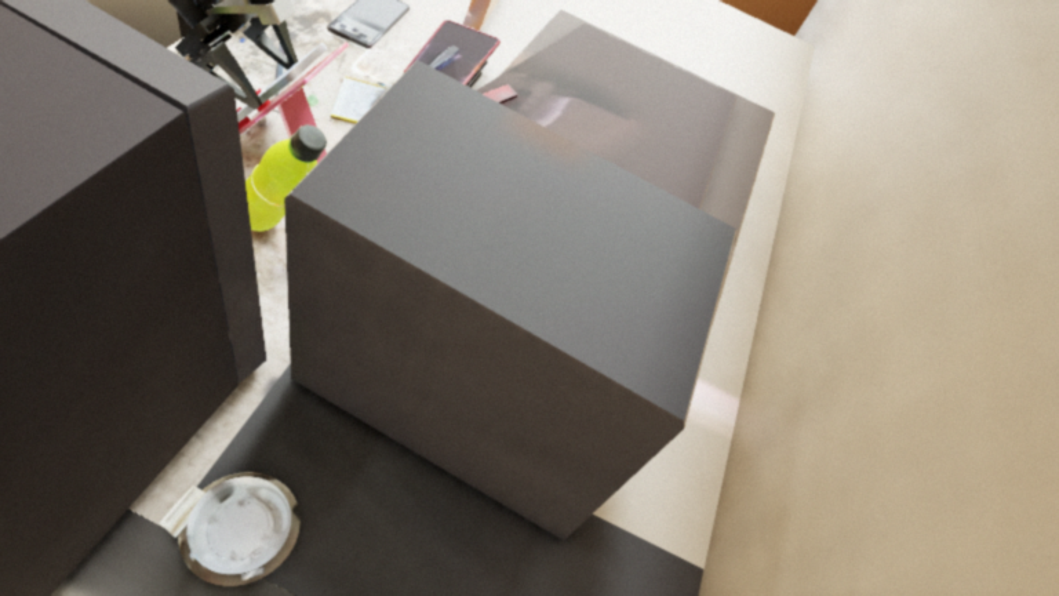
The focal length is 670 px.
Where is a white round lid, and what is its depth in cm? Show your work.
Position in the image: (243, 513)
Opposite edges: (195, 503), (281, 546)
Size in pixels = √((281 − 195)² + (546 − 503)²) = 96 px
Actual size ≈ 8.5 cm
Distance from the camera = focal length × actual size / size in pixels = 670 × 8.5 / 96 = 59.3 cm
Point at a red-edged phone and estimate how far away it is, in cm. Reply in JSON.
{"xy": [451, 32], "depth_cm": 103.3}
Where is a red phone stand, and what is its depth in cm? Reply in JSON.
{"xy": [294, 117], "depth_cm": 82.2}
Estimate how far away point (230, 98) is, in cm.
42.4
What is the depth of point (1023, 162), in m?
0.502
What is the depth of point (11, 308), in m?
0.351
